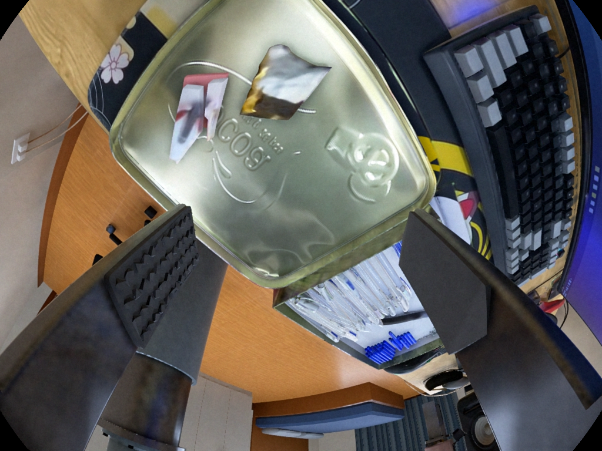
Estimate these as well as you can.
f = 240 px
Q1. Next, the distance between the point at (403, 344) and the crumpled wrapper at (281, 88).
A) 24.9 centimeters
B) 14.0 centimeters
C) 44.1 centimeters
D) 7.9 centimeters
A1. C

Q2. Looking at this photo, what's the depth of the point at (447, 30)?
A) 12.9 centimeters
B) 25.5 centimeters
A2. A

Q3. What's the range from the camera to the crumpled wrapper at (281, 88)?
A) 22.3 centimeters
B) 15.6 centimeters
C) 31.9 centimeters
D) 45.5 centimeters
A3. B

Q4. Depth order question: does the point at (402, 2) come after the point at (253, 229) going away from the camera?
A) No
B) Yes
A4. A

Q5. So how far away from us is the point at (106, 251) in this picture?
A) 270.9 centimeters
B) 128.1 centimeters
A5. B

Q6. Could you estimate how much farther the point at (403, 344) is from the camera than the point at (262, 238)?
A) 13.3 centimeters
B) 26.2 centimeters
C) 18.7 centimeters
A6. A

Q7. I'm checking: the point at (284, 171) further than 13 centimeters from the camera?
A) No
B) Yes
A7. B

